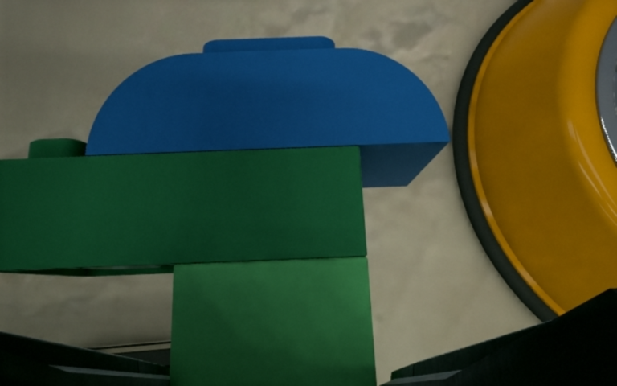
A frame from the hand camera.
**Judge whether the surface at 401,81 lies more than 10 cm away from the camera. Format: JSON**
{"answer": false}

**From the camera, how far is the surface at 253,348? (in centimetres) Format: JSON**
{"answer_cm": 6.2}

**How far back from the lens is the surface at 282,372? (in centimetres) Format: JSON**
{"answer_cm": 6.2}

